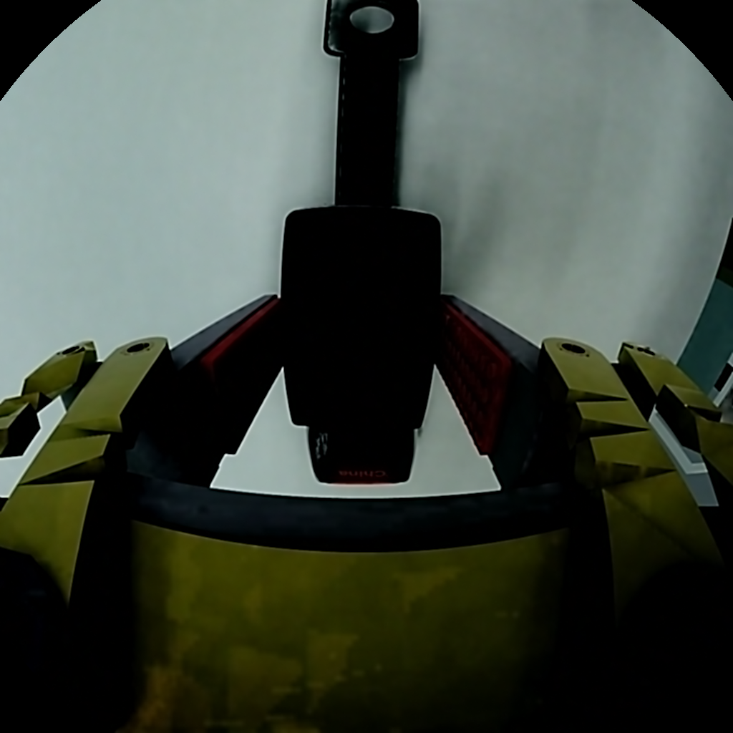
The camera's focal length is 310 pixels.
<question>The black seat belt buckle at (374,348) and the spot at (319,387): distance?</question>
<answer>2.2 cm.</answer>
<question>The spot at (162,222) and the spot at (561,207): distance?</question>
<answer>16.9 cm.</answer>
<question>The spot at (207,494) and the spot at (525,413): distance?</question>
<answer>4.6 cm.</answer>
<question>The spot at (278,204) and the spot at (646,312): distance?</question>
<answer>19.7 cm.</answer>
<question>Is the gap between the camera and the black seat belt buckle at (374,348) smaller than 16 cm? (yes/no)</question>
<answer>Yes.</answer>
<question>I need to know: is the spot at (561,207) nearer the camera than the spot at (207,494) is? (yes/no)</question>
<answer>No.</answer>
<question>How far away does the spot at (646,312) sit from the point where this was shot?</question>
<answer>12.6 cm.</answer>
